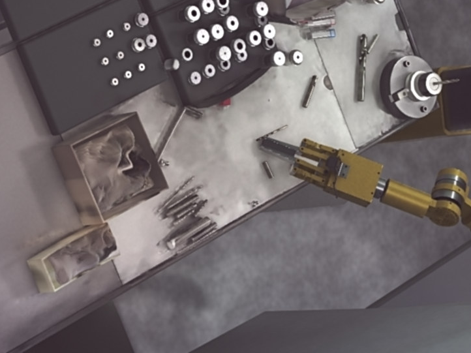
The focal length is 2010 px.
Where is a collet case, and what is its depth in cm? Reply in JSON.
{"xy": [73, 87], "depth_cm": 365.7}
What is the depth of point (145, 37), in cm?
375.2
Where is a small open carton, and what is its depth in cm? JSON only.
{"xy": [49, 278], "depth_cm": 356.3}
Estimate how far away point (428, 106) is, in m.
4.18
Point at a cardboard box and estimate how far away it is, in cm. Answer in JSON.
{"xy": [126, 170], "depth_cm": 368.0}
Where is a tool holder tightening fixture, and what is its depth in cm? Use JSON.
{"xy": [392, 81], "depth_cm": 412.3}
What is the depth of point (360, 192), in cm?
392.2
